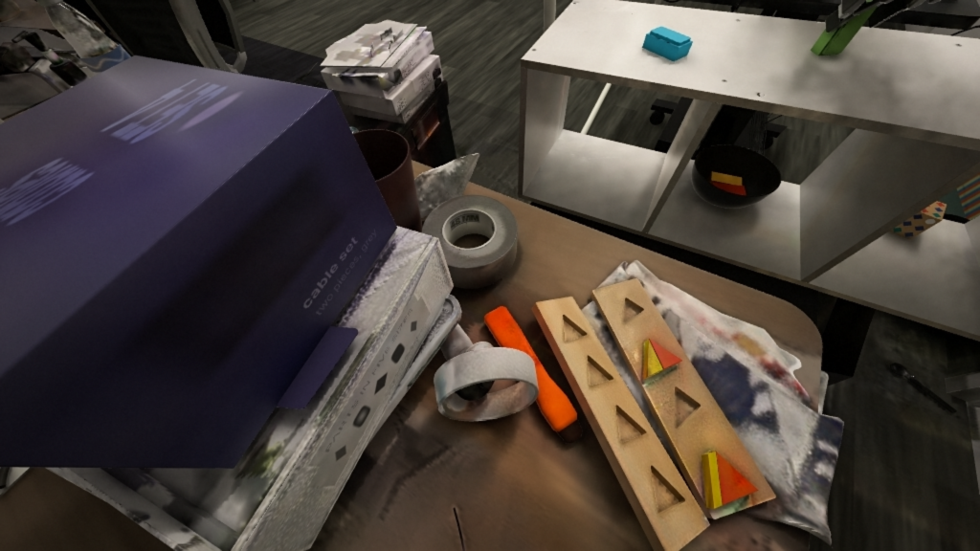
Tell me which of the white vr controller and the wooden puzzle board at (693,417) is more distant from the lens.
The wooden puzzle board

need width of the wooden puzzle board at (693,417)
Approx. 0.058 meters

